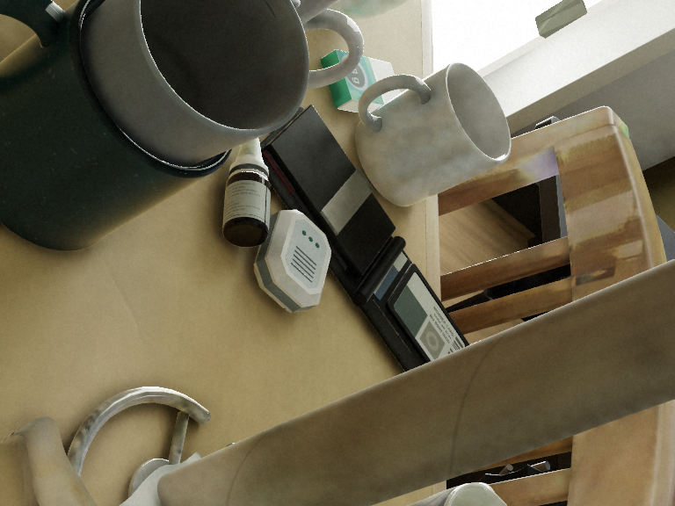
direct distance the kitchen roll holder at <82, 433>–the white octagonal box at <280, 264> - 0.177 m
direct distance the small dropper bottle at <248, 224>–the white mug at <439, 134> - 0.180 m
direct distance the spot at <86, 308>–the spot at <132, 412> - 0.055 m
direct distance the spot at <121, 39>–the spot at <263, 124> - 0.073 m
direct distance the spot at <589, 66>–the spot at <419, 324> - 1.728 m
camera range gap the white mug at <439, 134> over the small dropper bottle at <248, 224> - 0.121 m
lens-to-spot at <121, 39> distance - 0.472 m
